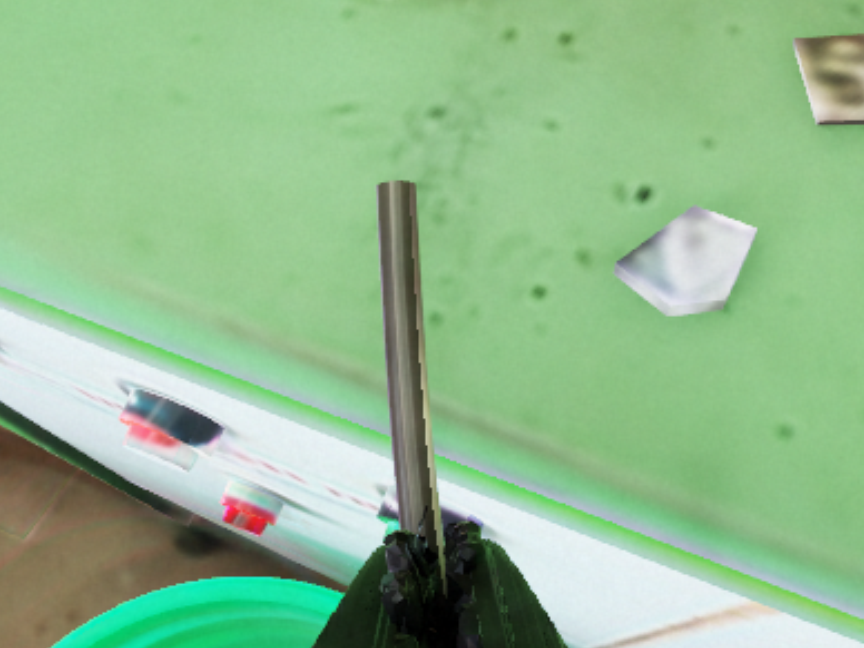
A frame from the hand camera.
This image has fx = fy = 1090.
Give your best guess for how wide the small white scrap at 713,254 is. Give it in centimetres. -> 1.6 centimeters
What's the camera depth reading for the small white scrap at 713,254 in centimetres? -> 17.4 centimeters
